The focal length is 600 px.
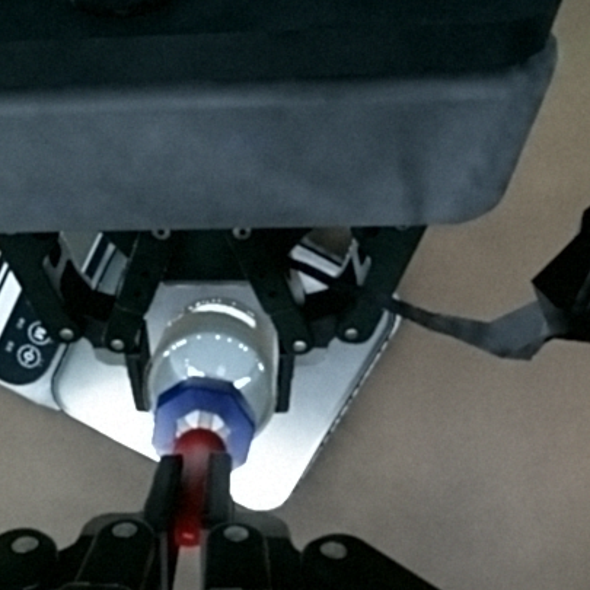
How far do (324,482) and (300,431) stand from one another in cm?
5.7

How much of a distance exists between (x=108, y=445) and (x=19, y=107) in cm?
28.9

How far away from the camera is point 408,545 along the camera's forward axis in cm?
36.3

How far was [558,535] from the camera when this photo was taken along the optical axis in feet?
1.21

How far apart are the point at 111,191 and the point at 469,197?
0.06 metres

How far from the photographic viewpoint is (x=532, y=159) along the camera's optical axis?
1.086 feet

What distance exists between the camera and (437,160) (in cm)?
9.2

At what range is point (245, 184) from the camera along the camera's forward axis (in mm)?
92

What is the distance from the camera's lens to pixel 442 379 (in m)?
0.35

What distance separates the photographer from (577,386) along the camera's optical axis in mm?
354

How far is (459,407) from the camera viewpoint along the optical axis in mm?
350

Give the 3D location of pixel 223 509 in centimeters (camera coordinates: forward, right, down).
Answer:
(12.7, -1.6, 4.7)

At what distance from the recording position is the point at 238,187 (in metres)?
0.09

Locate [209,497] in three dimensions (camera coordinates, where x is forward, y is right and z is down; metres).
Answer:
(0.132, -0.020, 0.046)

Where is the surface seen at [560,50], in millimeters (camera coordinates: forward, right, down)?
(323, 125, -118)
